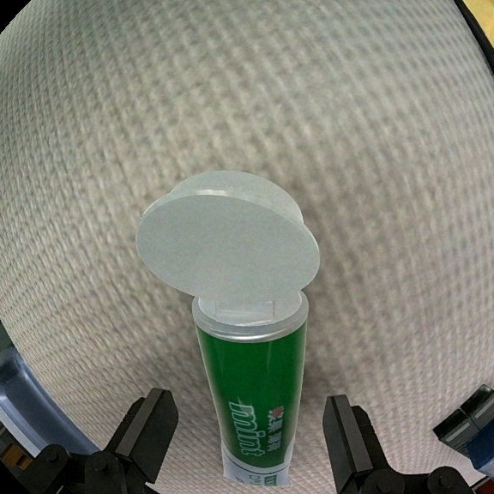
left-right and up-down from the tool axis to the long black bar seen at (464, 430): Right by 17.7 centimeters; down by 9.6 centimeters.
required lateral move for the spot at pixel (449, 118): Right.
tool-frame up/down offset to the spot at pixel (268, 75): Up by 13.4 centimeters.
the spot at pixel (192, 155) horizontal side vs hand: Left.
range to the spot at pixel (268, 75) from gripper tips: 13.7 centimeters.
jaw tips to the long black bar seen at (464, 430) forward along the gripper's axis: 1.3 centimeters.
